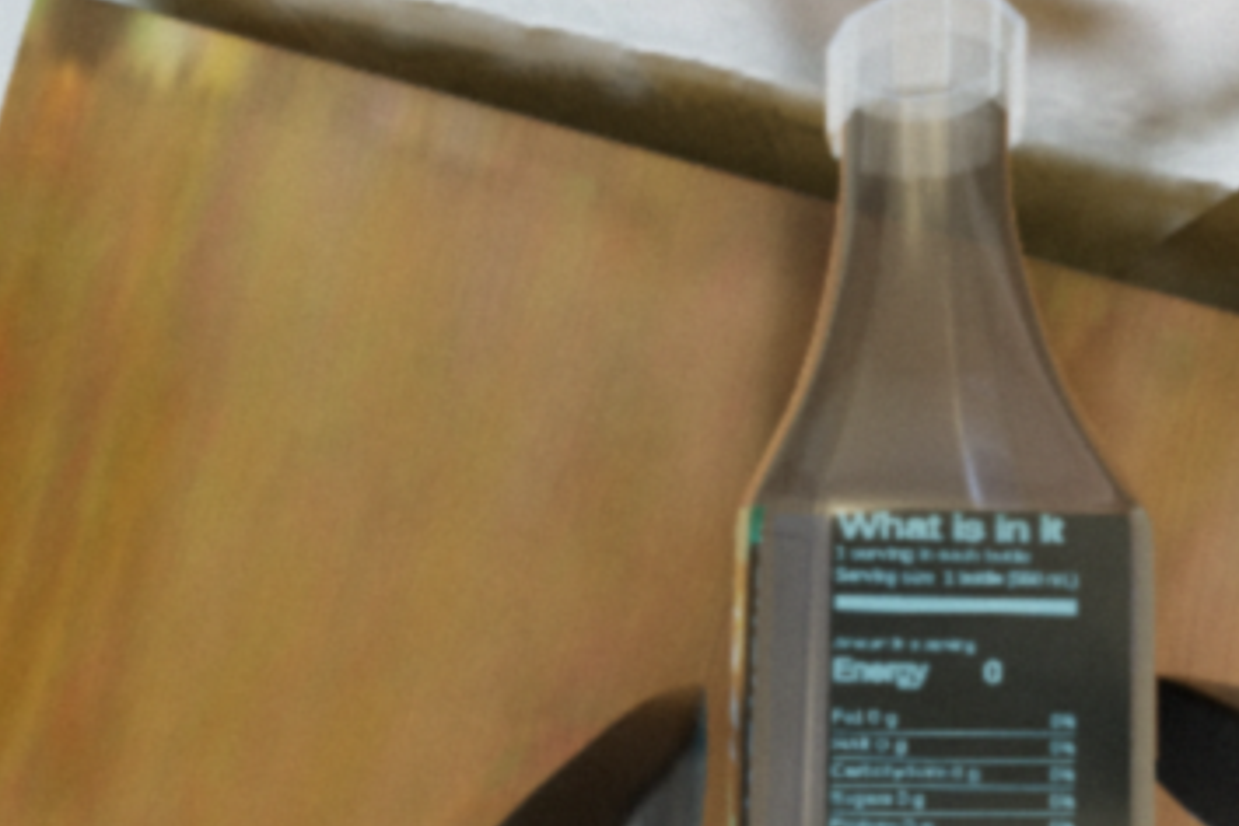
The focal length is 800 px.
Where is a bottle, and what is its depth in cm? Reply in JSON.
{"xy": [936, 698], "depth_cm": 11.5}
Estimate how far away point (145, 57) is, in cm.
17.8
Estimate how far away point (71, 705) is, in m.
0.176
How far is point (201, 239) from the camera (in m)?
0.178
